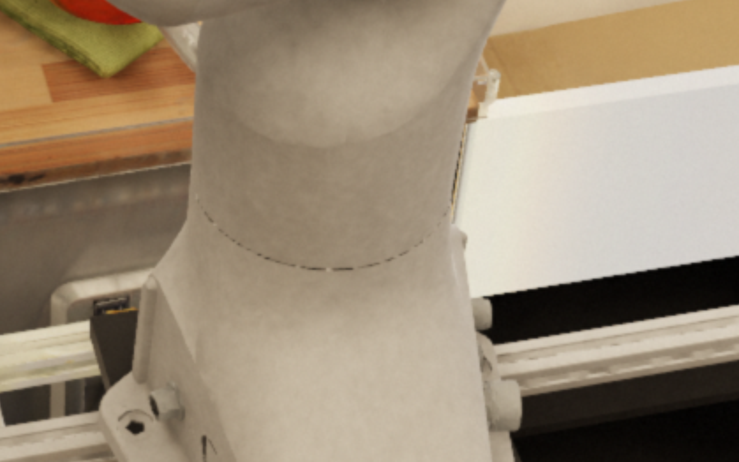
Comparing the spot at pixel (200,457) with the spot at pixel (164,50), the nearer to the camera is the spot at pixel (200,457).
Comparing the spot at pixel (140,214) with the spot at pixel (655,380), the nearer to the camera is the spot at pixel (140,214).
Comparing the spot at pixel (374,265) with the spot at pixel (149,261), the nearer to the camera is the spot at pixel (374,265).
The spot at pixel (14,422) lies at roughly 4.7 ft from the camera.
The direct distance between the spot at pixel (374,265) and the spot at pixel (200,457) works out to 0.4 ft.
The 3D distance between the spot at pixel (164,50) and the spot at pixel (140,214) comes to 0.3 ft.
